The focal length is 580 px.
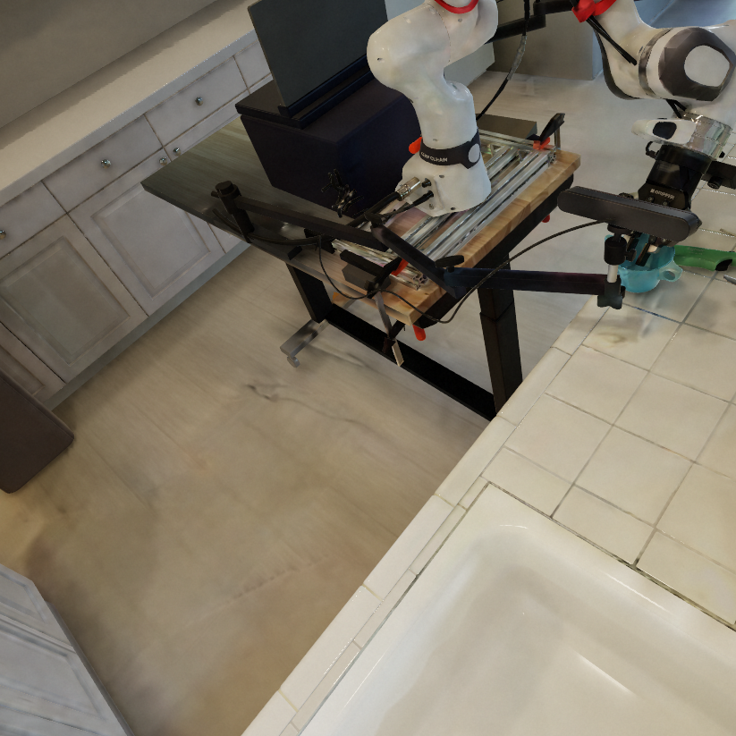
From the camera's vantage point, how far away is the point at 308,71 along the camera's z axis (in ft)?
4.110

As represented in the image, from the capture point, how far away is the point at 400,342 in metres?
2.137

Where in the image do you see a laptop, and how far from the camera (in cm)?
(295,34), 119.2 cm

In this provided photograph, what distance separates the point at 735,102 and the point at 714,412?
44.6 centimetres

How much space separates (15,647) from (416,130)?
5.160 feet

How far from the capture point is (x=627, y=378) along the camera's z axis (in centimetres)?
87.2

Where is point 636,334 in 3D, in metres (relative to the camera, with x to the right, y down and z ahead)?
(0.429, -0.055, 0.918)

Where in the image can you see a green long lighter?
[723, 258]

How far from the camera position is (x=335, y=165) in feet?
4.117

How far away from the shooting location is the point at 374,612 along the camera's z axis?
2.501 feet

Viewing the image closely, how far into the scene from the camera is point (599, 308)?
3.173 ft

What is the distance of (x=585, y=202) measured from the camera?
73.0 cm

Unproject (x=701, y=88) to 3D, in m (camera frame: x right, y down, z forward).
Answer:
(0.459, -0.386, 0.774)

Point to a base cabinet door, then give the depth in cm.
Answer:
[4, 596], 164.3 cm

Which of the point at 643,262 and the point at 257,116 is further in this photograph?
the point at 257,116

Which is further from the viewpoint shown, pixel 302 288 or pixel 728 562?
pixel 302 288

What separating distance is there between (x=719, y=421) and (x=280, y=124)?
3.536 feet

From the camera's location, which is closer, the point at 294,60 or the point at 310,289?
the point at 294,60

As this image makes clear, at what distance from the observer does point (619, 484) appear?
0.776 metres

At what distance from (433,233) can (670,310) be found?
51.3cm
